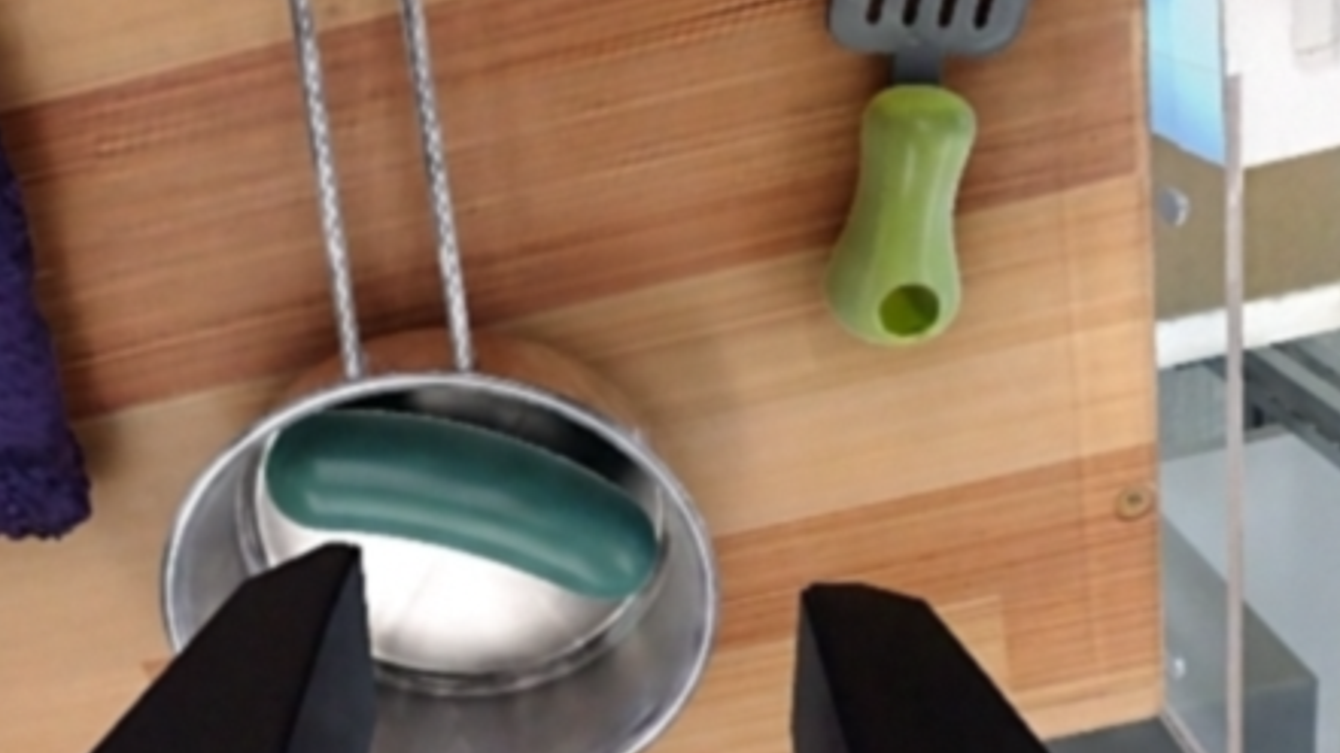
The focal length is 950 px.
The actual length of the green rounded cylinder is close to 7.2 cm.
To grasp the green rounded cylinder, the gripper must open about 2.2 cm.
